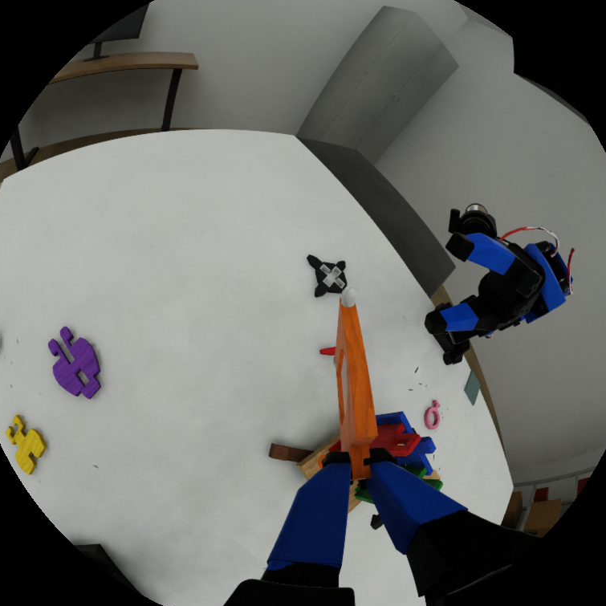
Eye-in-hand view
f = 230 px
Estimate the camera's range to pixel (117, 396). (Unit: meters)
0.145 meters
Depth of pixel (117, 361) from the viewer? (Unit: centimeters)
15.8 centimeters
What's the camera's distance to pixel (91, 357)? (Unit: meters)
0.140 meters
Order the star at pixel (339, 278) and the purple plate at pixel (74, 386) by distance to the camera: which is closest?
the purple plate
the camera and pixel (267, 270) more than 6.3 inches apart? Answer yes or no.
yes
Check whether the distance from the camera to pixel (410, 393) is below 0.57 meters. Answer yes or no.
yes
